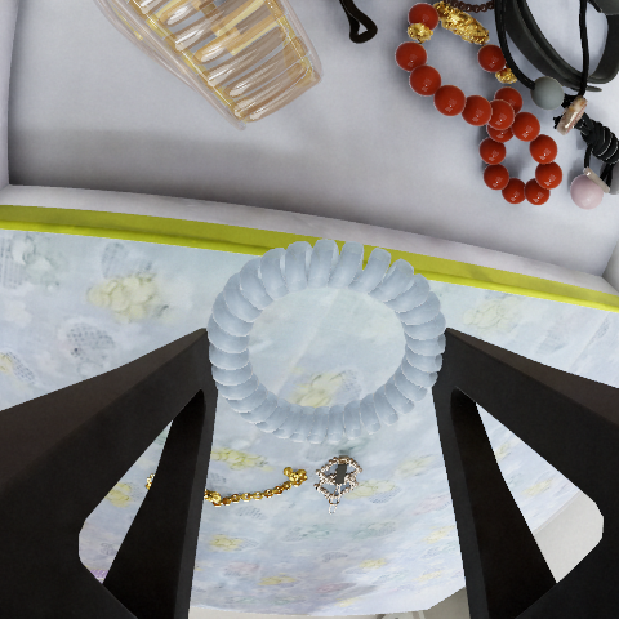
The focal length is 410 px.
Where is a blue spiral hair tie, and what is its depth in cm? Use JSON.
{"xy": [419, 323], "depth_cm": 7.7}
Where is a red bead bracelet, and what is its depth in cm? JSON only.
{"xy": [410, 56], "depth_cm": 10.6}
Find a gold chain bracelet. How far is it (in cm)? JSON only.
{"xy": [298, 475], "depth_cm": 21.9}
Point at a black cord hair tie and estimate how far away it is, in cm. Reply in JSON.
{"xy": [555, 96], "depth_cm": 10.5}
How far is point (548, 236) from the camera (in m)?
0.16
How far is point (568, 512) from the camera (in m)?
1.16
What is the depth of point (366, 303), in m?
0.17
